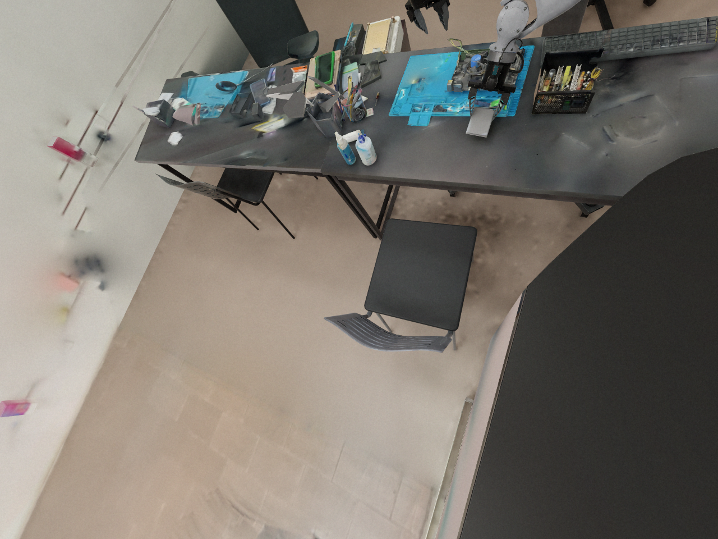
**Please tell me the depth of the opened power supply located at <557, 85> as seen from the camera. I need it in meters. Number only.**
0.960

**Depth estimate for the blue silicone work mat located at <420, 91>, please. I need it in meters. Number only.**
1.164

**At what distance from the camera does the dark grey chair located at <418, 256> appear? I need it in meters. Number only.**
1.321

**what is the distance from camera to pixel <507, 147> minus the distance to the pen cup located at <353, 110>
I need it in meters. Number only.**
-0.201

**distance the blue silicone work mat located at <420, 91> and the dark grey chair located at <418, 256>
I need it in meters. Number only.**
0.669

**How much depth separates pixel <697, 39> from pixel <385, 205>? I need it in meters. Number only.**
1.114

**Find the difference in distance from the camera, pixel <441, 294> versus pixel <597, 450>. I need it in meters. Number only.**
0.813

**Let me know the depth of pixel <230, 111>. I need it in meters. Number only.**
1.527

